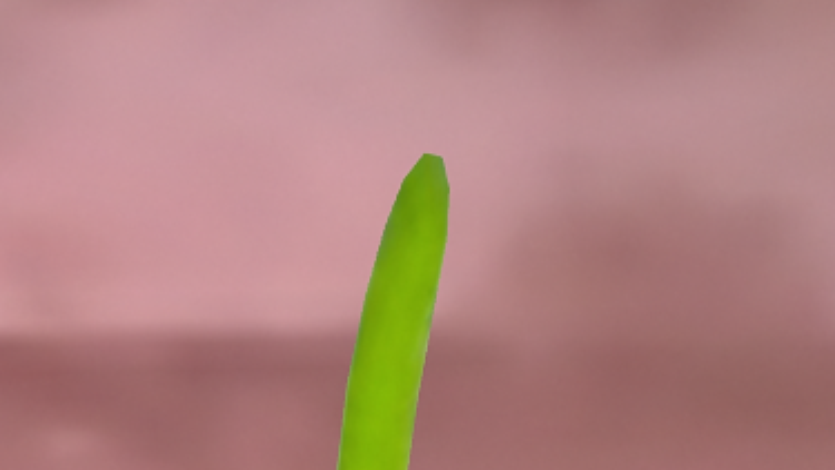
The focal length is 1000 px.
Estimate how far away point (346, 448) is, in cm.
16.2
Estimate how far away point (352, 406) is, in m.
0.160
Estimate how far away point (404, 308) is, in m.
0.155
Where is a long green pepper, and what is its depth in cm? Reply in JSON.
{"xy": [375, 446], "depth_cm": 16.0}
